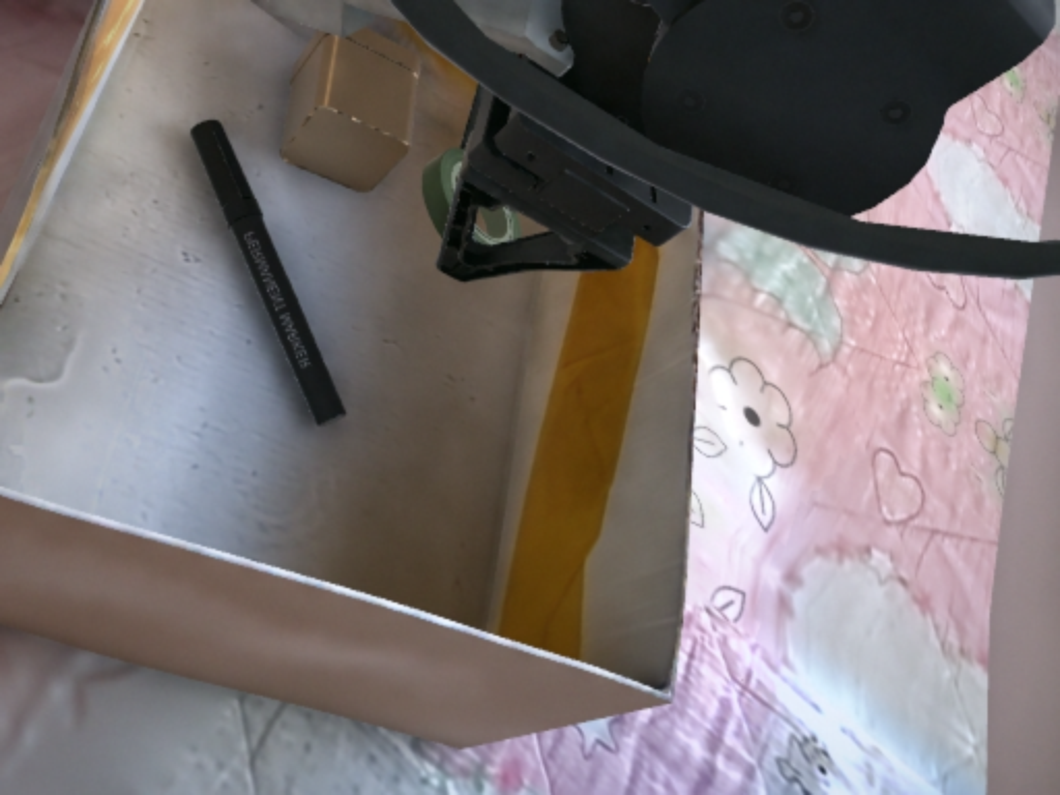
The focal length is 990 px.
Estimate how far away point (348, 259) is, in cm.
44.6
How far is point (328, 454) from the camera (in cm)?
40.7
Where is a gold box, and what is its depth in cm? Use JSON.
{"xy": [352, 127], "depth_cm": 42.1}
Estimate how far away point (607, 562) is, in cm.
36.7
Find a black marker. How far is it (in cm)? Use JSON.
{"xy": [315, 396], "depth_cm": 39.9}
